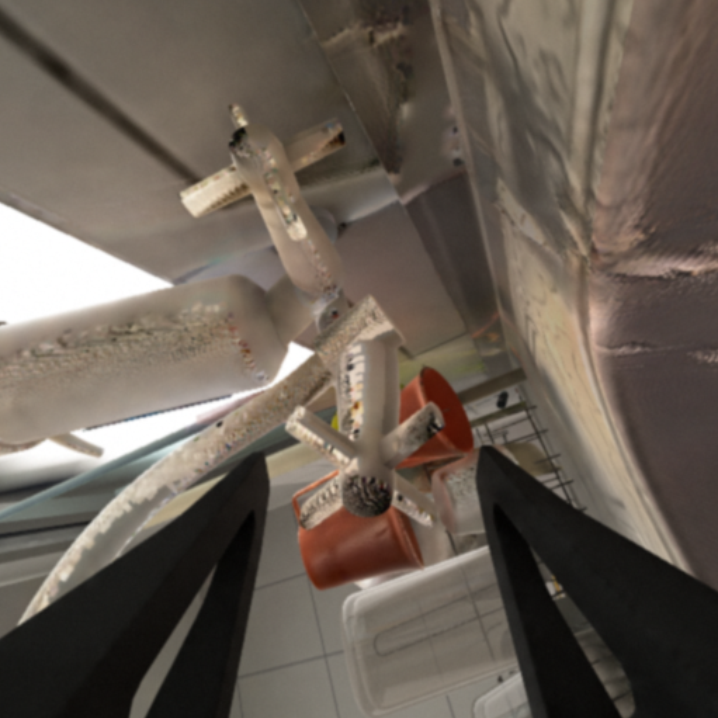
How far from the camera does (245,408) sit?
0.17m

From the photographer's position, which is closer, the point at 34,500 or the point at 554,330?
the point at 554,330

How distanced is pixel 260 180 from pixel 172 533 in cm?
9.6

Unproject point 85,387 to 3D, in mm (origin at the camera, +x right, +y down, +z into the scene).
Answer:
(-115, 11, 169)

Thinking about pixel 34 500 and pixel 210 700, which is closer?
pixel 210 700

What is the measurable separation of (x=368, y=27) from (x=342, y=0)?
0.01 meters

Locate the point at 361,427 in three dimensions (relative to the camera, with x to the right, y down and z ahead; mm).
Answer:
(1, 20, 117)

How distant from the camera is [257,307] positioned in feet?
0.58

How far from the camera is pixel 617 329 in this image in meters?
0.14

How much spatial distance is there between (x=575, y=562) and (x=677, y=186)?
3.27 inches

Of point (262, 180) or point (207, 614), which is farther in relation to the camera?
point (262, 180)

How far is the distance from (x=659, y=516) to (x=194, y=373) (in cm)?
21.2

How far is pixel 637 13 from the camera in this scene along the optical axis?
0.05 m

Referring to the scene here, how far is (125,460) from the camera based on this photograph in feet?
2.25

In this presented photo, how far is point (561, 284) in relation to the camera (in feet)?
0.47

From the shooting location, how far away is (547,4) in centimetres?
6.7

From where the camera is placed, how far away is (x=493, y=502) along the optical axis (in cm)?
9.7
